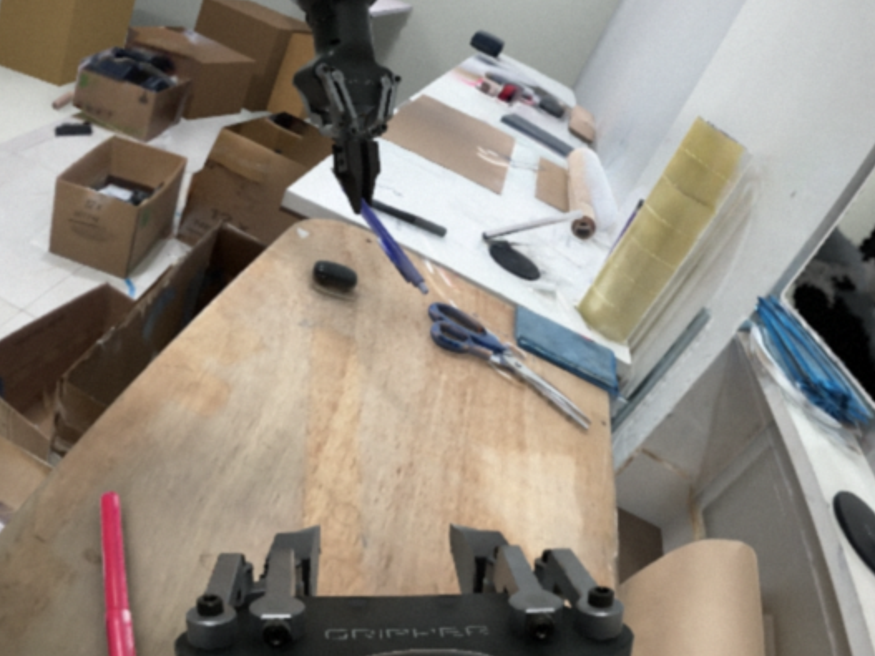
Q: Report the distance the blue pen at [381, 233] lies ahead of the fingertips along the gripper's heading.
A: Roughly 262 millimetres ahead of the tips.
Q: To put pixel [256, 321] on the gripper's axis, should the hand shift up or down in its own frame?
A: It's up.
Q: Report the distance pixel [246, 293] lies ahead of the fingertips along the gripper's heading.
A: Roughly 406 millimetres ahead of the tips.
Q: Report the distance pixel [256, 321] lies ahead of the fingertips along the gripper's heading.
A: Roughly 377 millimetres ahead of the tips.
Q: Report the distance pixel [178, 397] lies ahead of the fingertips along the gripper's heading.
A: Roughly 264 millimetres ahead of the tips.
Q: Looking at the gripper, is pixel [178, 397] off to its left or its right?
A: Looks like left.
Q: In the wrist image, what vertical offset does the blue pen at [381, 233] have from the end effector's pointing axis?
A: Looks like 154 millimetres up.
